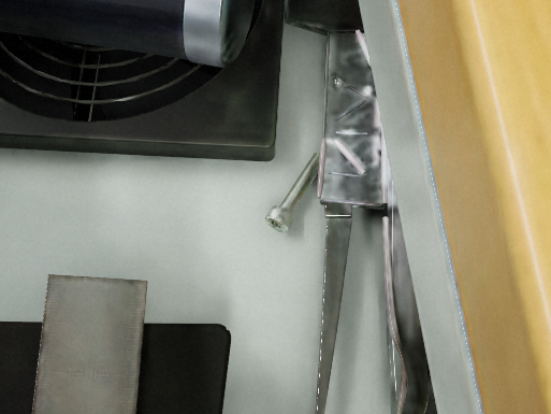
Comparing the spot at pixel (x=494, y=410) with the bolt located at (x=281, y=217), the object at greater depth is the bolt located at (x=281, y=217).
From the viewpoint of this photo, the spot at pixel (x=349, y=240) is 25.9 cm away.
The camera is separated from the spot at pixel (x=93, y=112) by 28.3 cm.
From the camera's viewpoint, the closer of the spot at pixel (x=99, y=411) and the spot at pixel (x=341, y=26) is the spot at pixel (x=99, y=411).
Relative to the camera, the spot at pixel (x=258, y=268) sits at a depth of 26.6 cm.
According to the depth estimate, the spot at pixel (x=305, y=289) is 26.3 cm from the camera.
